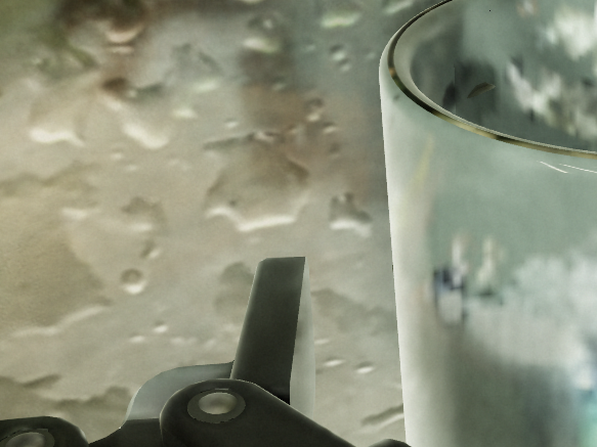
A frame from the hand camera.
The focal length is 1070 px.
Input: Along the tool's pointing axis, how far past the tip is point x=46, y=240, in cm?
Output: Point x=46, y=240: 2.9 cm.
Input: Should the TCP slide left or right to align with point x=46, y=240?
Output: Should be left.
